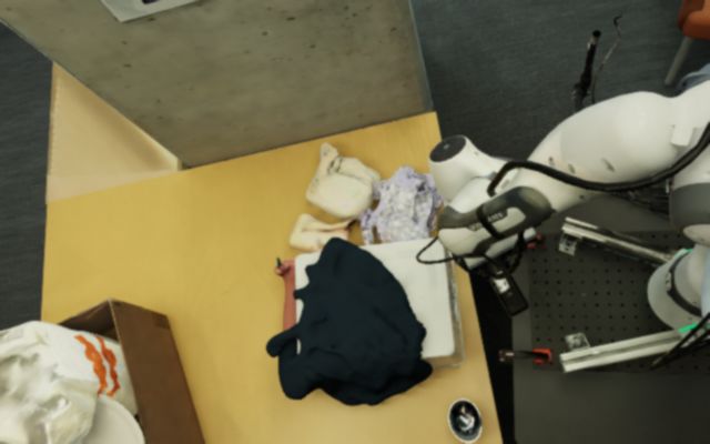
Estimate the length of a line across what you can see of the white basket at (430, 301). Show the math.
True size ≈ 32.1 cm
Edge pixels: (399, 242), (463, 357)
Size in the image = √((463 - 399)² + (357 - 242)²) = 132 px
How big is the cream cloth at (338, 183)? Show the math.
True size ≈ 17.1 cm
Edge pixels: (317, 172), (372, 201)
Size in the image = √((372 - 317)² + (201 - 172)²) = 62 px
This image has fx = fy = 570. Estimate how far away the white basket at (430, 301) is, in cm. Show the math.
Distance = focal length × true size / size in the image = 570 × 32.1 / 132 = 138.6 cm
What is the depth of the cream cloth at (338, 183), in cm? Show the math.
Distance = focal length × true size / size in the image = 570 × 17.1 / 62 = 157.2 cm
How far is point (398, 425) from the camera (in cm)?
137.5
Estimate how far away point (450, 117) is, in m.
2.395
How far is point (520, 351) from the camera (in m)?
1.223
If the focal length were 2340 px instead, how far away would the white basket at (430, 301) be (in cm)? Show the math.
Distance = focal length × true size / size in the image = 2340 × 32.1 / 132 = 569.0 cm
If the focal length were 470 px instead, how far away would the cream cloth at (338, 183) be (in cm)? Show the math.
Distance = focal length × true size / size in the image = 470 × 17.1 / 62 = 129.6 cm
